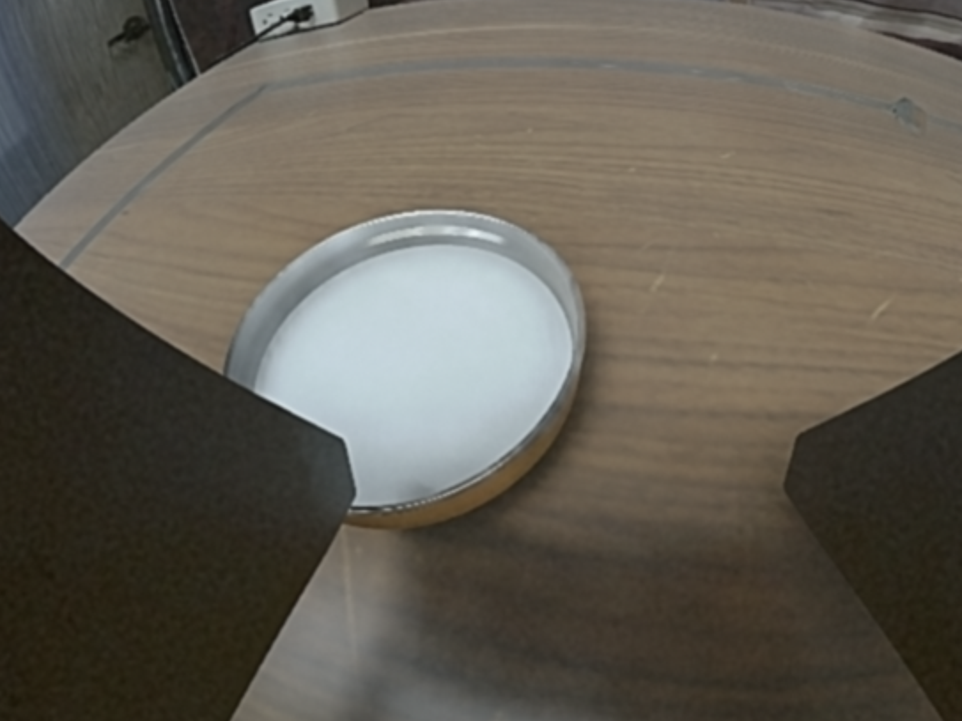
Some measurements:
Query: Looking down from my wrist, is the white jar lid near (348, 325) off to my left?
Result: Yep
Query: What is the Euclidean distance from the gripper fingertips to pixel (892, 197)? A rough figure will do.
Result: 17 centimeters
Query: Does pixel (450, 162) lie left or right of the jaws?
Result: Left
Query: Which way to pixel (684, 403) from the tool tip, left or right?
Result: Right
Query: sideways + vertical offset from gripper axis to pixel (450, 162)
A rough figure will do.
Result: Left by 4 centimeters, then up by 5 centimeters
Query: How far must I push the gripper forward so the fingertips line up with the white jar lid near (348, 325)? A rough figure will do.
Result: 5 centimeters
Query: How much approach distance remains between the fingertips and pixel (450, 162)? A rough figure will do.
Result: 13 centimeters
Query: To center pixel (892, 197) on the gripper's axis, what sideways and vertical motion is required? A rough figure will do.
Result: Right by 14 centimeters, then up by 5 centimeters
